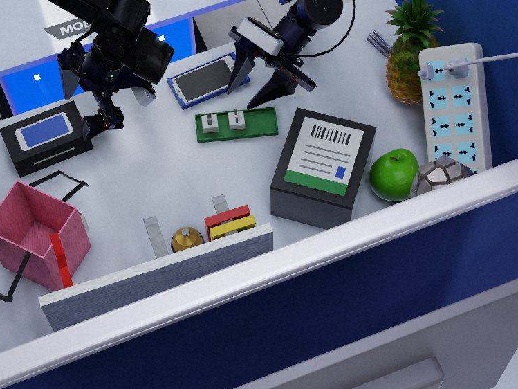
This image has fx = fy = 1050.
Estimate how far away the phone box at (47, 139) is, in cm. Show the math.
True span ~ 8.6 cm
Endpoints: (37, 114), (57, 163)
Span in the image = sqrt((57 - 37)**2 + (163 - 114)**2) = 53 px
Distance = focal length * true span / span in the image = 1050 * 8.6 / 53 = 170.4 cm
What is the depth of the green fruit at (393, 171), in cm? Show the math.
True span ~ 8.5 cm
Endpoints: (384, 199), (402, 148)
Span in the image = sqrt((402 - 384)**2 + (199 - 148)**2) = 54 px
Distance = focal length * true span / span in the image = 1050 * 8.5 / 54 = 165.3 cm
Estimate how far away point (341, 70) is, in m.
1.811
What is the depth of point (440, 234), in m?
1.216
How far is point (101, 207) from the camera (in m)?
1.698
